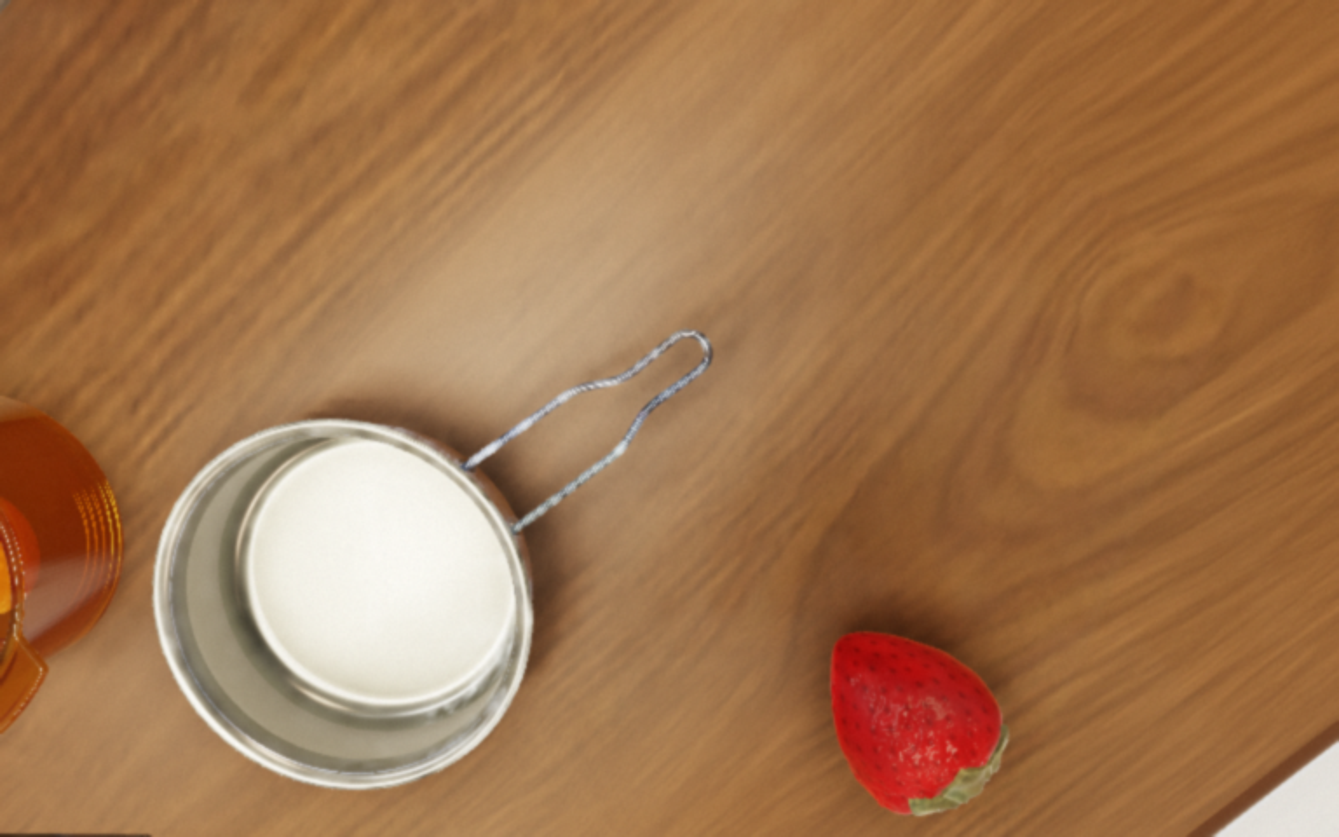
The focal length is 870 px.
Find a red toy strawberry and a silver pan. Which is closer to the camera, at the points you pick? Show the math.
Red toy strawberry: at (933, 740), depth ≈ 20.1 cm
Silver pan: at (325, 543), depth ≈ 24.3 cm
Comparison: 20.1 < 24.3
Answer: red toy strawberry
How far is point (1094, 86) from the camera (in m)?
0.21
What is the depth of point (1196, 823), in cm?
24.2
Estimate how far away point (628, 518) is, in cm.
23.8
